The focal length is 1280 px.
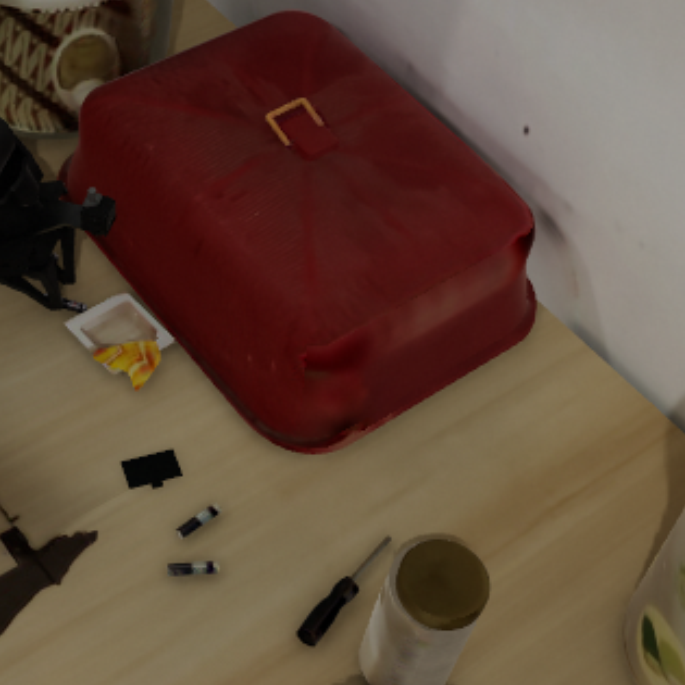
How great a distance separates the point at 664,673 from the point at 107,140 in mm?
675

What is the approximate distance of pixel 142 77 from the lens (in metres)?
1.230

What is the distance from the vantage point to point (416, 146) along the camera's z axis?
47.65 inches

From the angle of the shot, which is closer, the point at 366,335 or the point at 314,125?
the point at 366,335

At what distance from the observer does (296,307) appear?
1088 millimetres

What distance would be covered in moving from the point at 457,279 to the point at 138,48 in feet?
1.351

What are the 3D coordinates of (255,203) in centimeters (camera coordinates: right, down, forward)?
(-7.8, -12.5, 114.1)

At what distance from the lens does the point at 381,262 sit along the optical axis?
3.691ft

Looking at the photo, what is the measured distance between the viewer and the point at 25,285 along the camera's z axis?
1.178 metres

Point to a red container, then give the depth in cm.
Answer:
[238,194], 114.6 cm

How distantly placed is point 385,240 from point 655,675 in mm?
421

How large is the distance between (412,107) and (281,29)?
16.3 cm

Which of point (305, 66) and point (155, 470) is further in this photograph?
point (305, 66)

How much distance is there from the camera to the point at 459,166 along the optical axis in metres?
1.207

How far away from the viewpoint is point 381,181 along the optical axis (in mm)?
1174

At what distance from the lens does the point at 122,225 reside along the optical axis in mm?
1228

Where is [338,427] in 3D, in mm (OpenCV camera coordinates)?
(-5, 76, 1160)

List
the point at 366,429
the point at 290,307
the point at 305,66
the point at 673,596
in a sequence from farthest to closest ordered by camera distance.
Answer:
the point at 305,66
the point at 366,429
the point at 290,307
the point at 673,596

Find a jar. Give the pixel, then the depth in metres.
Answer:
[399,655], 0.967 metres
